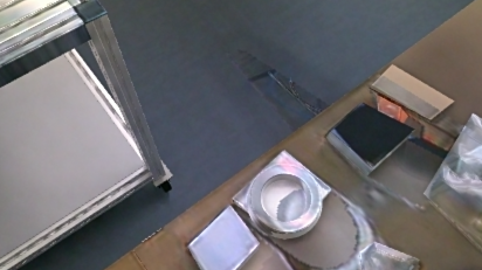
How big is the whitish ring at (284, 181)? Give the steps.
Actual span ≈ 12.5 cm
Opposite edges: (257, 227), (312, 172)
Span in pixels = √((312 - 257)² + (227 - 172)²) = 78 px
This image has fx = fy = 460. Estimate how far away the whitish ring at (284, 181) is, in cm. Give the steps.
Depth = focal length · actual span / span in pixels = 460 · 12.5 / 78 = 73.7 cm
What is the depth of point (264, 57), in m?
1.728
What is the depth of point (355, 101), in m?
0.799
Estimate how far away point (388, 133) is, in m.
0.735
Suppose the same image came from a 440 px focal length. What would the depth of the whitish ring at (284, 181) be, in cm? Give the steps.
Depth = focal length · actual span / span in pixels = 440 · 12.5 / 78 = 70.5 cm
